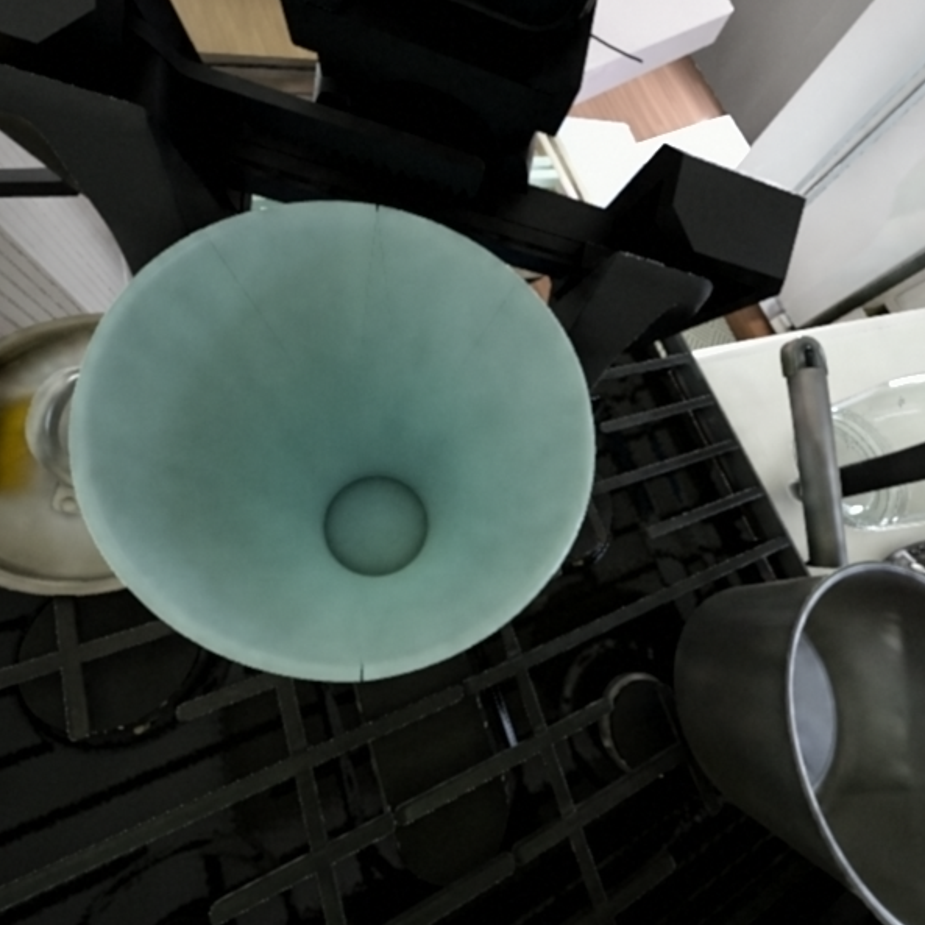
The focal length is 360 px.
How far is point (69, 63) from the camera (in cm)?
6.1
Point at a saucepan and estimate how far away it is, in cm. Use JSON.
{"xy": [819, 730], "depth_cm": 28.3}
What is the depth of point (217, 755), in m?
0.25
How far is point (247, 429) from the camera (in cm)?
9.8
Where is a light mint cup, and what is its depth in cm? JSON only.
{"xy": [440, 450], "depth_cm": 14.3}
